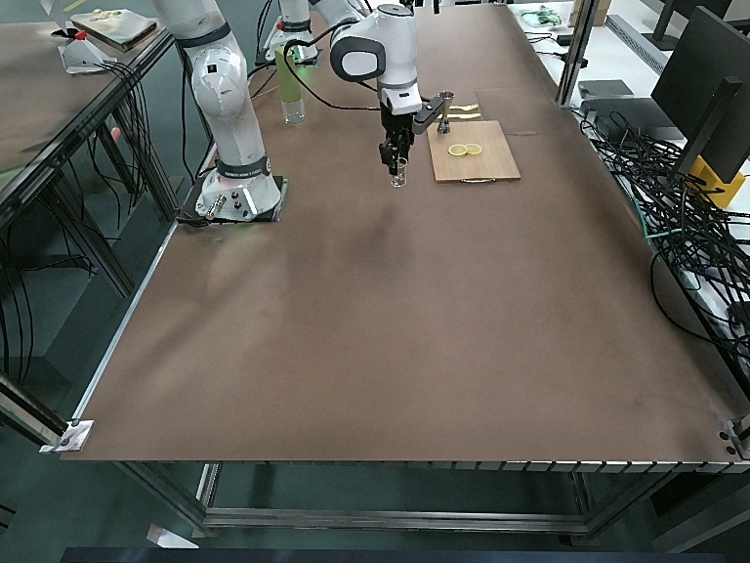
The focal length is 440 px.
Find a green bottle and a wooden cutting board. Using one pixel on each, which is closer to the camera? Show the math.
Green bottle: pixel (296, 113), depth ≈ 147.9 cm
Wooden cutting board: pixel (495, 157), depth ≈ 129.8 cm
Comparison: 129.8 < 147.9
Answer: wooden cutting board
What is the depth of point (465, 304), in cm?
93.8
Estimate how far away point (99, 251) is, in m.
1.80
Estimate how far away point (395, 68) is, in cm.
89.3
